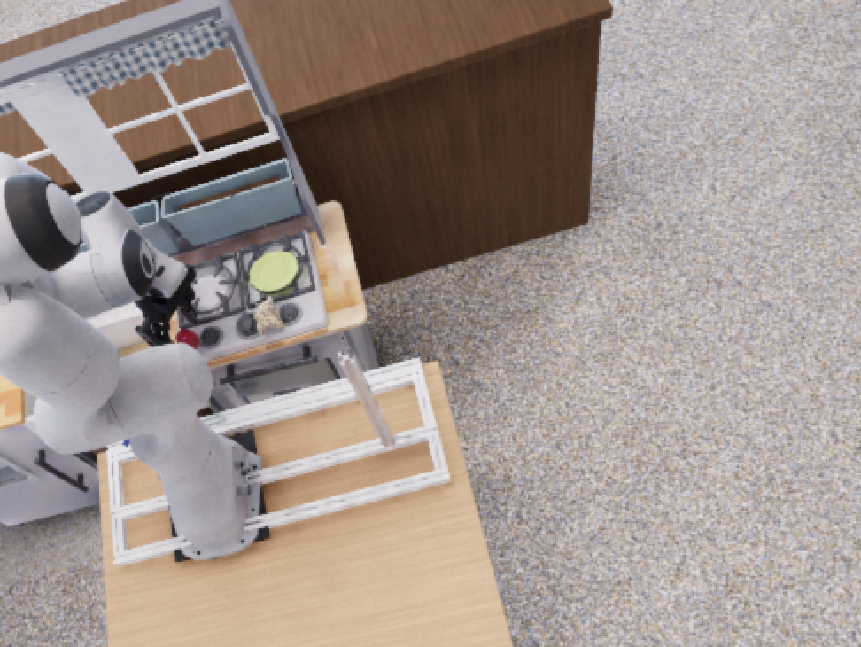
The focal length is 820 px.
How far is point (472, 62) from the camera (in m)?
1.561
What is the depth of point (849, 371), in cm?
182.4
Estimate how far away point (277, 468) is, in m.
1.422
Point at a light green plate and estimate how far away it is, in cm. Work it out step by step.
Position in the image: (266, 272)
Edges: (249, 272), (295, 272)
Apparent size = 295 − 249 = 46 px
Real size ≈ 9.2 cm
Depth = focal length × real size / apparent size = 820 × 9.2 / 46 = 164.0 cm
